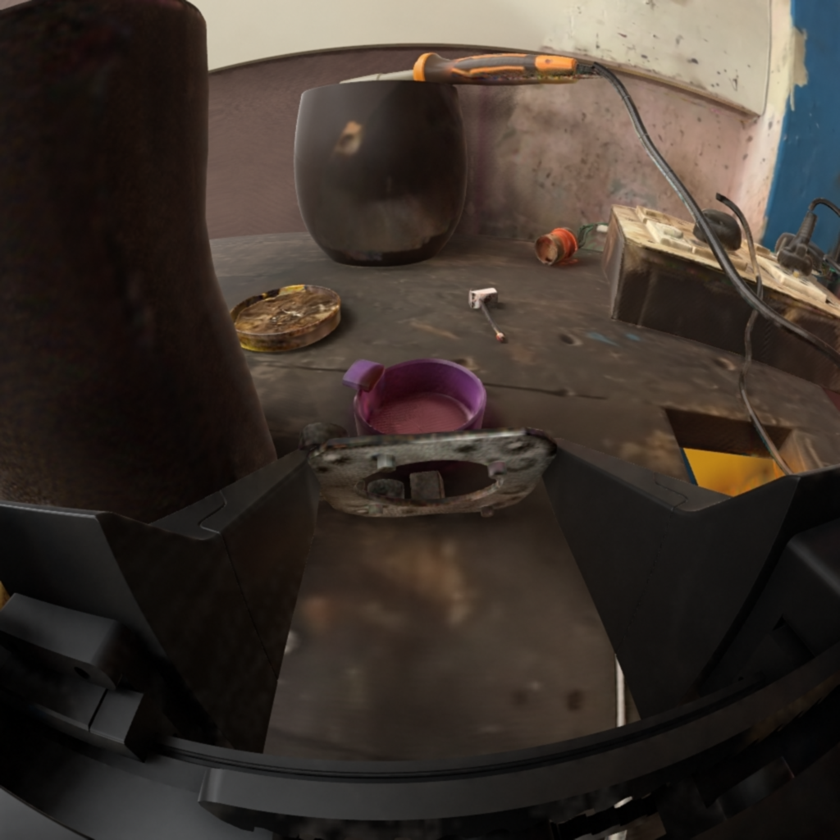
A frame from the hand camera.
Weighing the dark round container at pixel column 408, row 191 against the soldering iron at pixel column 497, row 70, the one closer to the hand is the dark round container.
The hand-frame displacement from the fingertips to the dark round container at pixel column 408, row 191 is 0.2 cm to the right, 10.7 cm up and 22.3 cm forward.
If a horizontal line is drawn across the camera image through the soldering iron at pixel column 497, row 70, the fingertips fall below it.
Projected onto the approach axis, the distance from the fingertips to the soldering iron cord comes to 12.4 cm.
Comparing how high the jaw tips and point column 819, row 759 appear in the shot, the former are higher.
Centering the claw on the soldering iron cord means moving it 15.2 cm to the right and 12.1 cm up.
